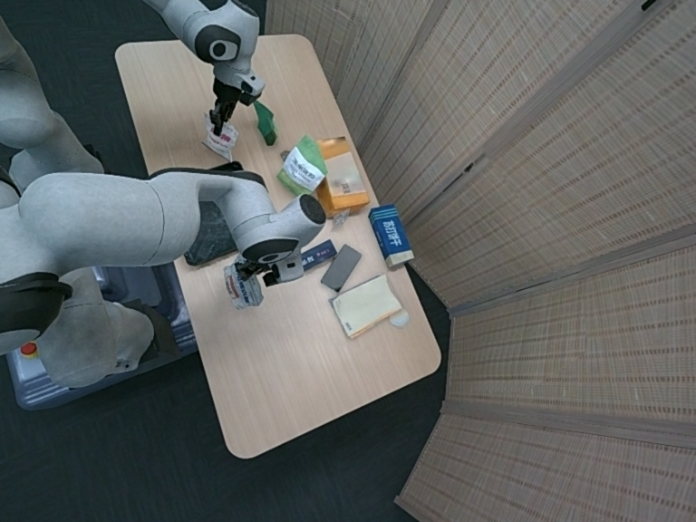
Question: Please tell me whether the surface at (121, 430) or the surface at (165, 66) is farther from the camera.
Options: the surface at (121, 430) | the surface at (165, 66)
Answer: the surface at (121, 430)

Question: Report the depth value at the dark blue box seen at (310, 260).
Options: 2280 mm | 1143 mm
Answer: 1143 mm

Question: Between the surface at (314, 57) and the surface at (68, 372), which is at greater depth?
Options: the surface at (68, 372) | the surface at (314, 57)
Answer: the surface at (314, 57)

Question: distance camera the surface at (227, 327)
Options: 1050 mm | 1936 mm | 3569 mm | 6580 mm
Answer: 1050 mm

